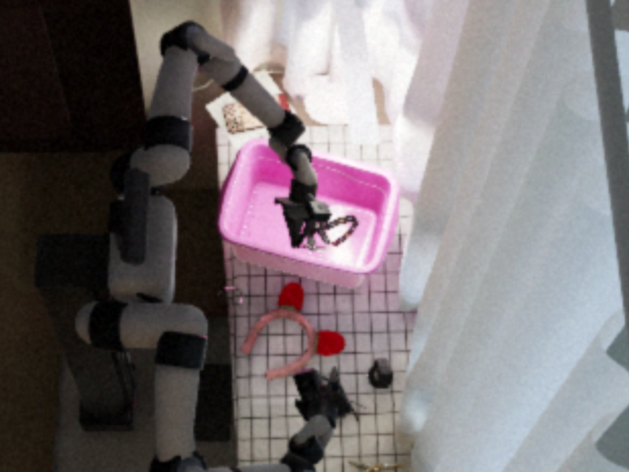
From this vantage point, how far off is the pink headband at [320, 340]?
3.39 meters
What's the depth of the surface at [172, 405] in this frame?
2.76 meters
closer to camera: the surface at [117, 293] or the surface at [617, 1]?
The surface at [617, 1]
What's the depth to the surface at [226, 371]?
3.95 meters
